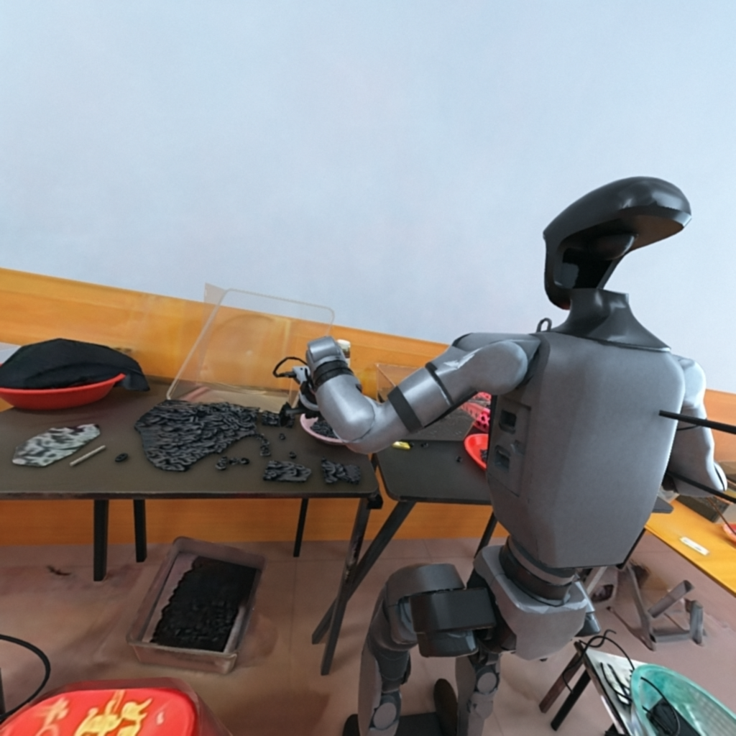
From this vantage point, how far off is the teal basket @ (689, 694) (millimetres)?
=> 620 mm
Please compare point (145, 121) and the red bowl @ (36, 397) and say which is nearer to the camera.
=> the red bowl @ (36, 397)
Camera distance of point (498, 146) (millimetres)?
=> 849 mm
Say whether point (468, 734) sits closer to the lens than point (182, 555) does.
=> yes
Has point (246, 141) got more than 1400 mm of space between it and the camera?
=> no
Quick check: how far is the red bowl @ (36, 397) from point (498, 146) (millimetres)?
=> 1367 mm
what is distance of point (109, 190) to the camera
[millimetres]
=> 709 mm
